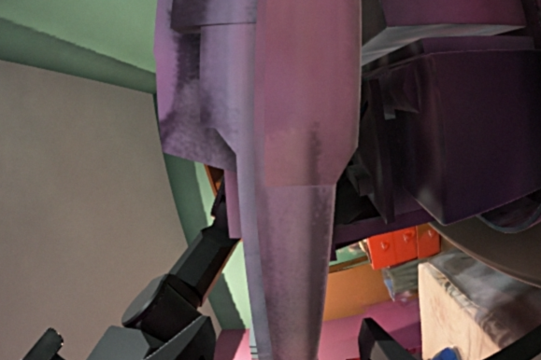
Q: How far forward of the tool tip is the point at (152, 295), along the tool axis?
A: 20.4 centimeters
Q: How far forward of the tool tip is the point at (483, 6), along the tool axis?
A: 2.2 centimeters
Q: How far forward of the tool tip is the point at (166, 20), along the tool axis?
A: 0.7 centimeters
Q: Estimate how far the point at (152, 295) sits to the left or right of the gripper tips.
A: left by 22.4 centimeters
Q: wrist view, how much up or down to line the jaws with the point at (166, 20)?
A: up by 10.3 centimeters
